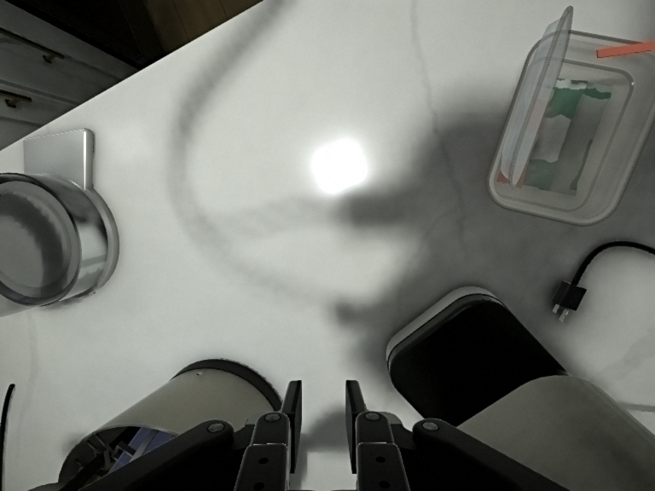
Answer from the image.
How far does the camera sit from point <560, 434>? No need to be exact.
0.14 meters
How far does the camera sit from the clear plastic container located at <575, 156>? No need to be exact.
0.28 meters
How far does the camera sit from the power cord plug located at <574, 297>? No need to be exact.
0.31 meters
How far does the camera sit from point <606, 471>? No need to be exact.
0.12 meters
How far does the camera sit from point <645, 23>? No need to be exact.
0.27 meters
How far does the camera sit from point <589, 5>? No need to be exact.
0.28 meters
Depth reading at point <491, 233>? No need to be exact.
0.32 meters
